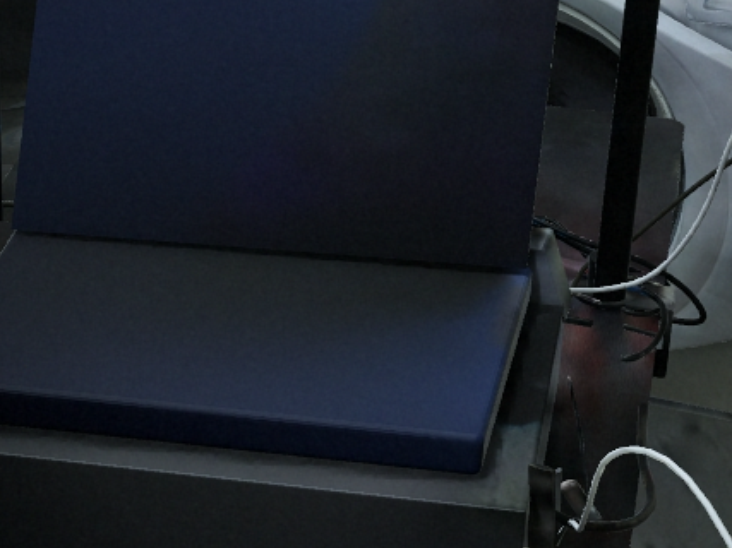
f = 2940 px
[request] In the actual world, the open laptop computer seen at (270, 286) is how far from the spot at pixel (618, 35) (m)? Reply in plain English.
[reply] The spot at pixel (618, 35) lies at a distance from the open laptop computer seen at (270, 286) of about 0.9 m.
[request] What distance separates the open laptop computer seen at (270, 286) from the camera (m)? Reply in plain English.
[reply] The distance between the lens and the open laptop computer seen at (270, 286) is 2.2 m.
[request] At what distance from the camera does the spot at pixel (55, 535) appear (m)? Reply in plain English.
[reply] The spot at pixel (55, 535) is at a depth of 2.1 m.
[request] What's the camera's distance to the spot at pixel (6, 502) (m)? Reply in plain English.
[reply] Along the camera's viewing axis, the spot at pixel (6, 502) is 2.0 m out.
